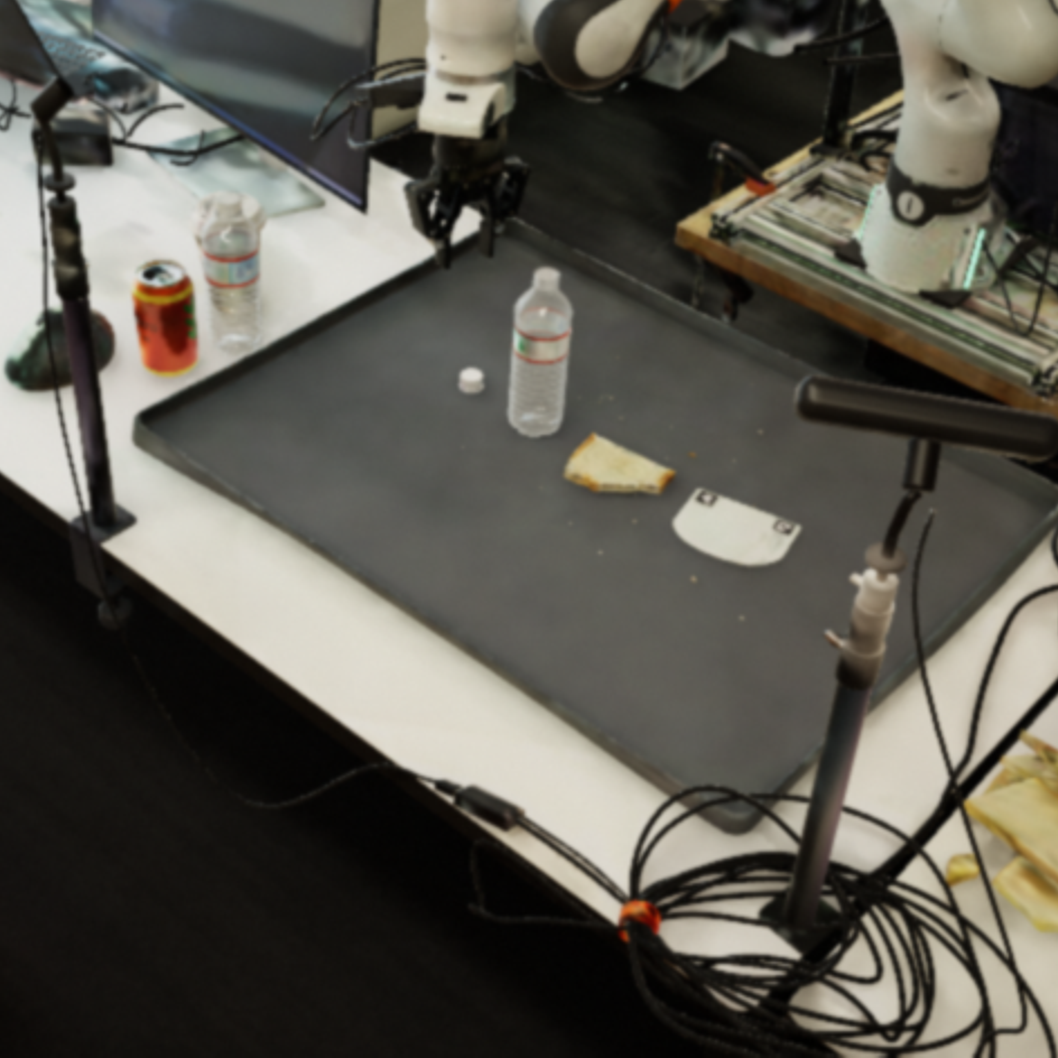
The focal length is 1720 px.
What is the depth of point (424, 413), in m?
1.905
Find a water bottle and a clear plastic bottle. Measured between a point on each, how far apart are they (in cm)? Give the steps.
Water bottle: pixel (545, 391), depth ≈ 183.6 cm
Clear plastic bottle: pixel (245, 337), depth ≈ 195.5 cm
Offset in the image plane ≈ 34.5 cm
Depth offset = 195.5 - 183.6 = 11.9 cm
Distance = sqrt(offset in the image plane^2 + depth offset^2) = sqrt(34.5^2 + 11.9^2) = 36.5 cm
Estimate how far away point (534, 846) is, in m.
1.452
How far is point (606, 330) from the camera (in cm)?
204.9
